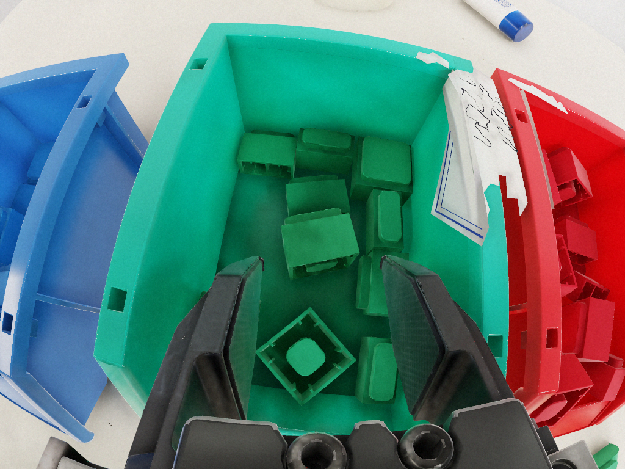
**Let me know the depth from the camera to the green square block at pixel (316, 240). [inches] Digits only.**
5.3

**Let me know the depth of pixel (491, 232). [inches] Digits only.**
3.4

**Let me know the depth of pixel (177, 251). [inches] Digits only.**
4.1

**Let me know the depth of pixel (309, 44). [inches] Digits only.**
4.4

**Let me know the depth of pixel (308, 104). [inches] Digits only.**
5.8

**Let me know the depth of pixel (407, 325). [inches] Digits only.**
3.0

